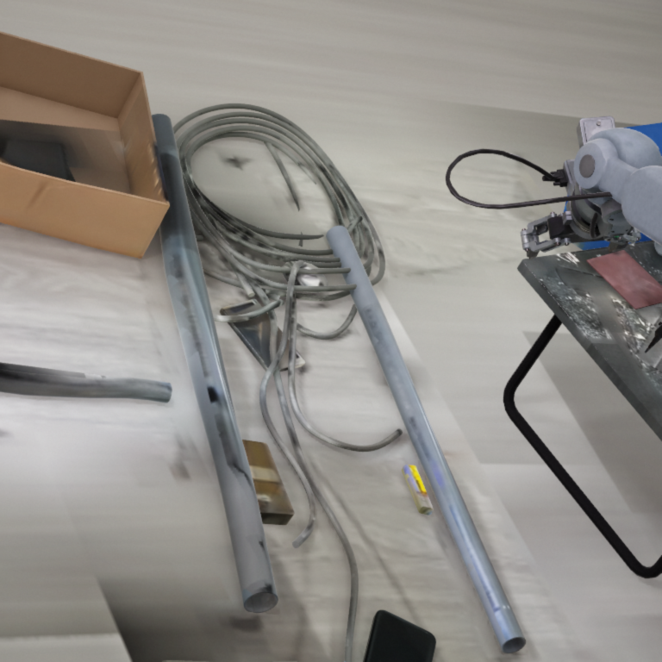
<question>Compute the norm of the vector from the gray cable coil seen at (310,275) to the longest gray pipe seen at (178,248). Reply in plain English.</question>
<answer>Around 0.22 metres.</answer>
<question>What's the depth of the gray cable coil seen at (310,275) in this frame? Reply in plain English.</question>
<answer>That's 3.40 metres.</answer>
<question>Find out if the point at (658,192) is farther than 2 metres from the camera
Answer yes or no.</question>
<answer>Yes</answer>
